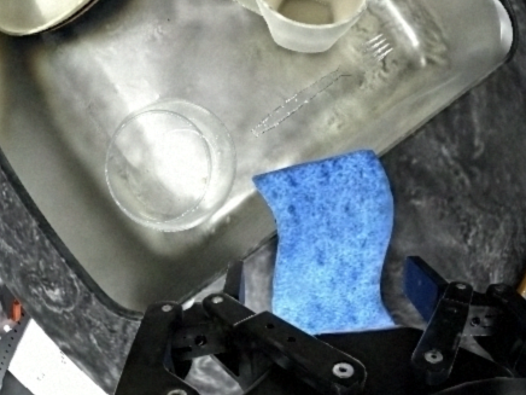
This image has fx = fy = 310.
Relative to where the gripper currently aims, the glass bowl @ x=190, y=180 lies 113 millimeters left and 23 millimeters up.
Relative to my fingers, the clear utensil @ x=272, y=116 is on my left.
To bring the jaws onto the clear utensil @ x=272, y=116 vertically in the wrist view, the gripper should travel 89 millimeters up.
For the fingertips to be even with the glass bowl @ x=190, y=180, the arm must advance 166 millimeters.
